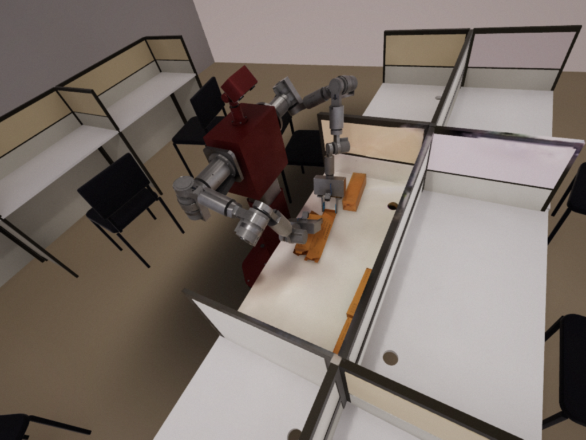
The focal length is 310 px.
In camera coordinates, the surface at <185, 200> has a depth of 104.7 cm.
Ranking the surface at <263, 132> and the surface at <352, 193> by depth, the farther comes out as the surface at <352, 193>.
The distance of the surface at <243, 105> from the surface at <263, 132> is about 17.9 cm.
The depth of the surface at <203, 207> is 108.8 cm.
